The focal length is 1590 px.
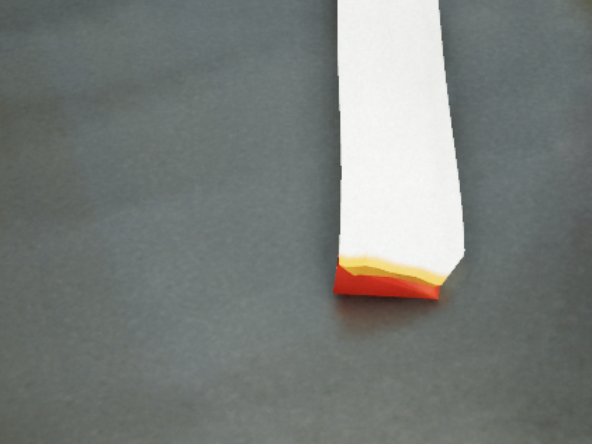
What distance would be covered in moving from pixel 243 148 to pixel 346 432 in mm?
76

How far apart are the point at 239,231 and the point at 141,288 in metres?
0.023

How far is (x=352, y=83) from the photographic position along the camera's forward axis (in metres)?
0.319

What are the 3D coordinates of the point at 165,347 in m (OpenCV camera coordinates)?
(-0.022, 0.022, 0.275)

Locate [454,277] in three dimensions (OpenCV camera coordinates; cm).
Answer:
(2.9, 1.0, 28.8)

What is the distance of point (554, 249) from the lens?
0.966 feet

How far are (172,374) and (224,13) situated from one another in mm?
108

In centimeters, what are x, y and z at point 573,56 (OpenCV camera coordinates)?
(6.0, -3.6, 34.0)

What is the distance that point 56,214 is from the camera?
30.0 cm

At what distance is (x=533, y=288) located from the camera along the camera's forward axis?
286 millimetres

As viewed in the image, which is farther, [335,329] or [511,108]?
[511,108]

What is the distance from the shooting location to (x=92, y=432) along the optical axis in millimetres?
260

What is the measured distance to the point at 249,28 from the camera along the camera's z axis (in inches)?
13.64

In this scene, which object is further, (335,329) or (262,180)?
(262,180)

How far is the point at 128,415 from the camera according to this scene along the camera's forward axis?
0.863ft

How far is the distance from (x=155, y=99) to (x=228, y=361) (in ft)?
0.248

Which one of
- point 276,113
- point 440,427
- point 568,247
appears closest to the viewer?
point 440,427

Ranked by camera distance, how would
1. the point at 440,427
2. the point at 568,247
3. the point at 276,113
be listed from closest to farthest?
the point at 440,427 → the point at 568,247 → the point at 276,113

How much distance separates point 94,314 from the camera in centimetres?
28.1

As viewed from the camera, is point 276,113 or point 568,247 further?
point 276,113

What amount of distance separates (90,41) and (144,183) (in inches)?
1.93

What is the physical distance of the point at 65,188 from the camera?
306 millimetres

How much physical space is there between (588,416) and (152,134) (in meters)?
0.107
